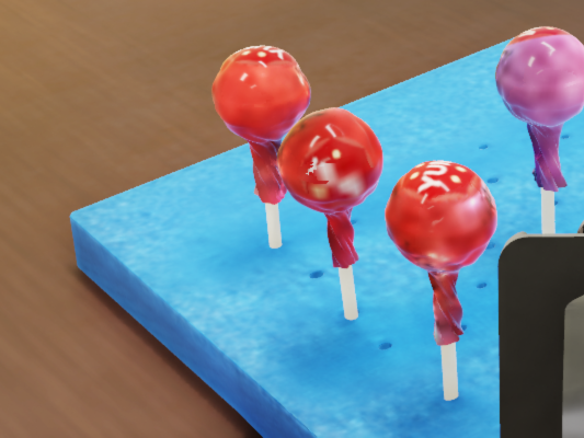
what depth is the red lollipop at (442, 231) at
410 mm
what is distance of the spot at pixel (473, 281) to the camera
491 mm
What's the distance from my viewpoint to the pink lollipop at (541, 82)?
465 mm
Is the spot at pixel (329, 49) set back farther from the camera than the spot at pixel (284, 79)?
yes
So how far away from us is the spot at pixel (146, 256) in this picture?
518 mm
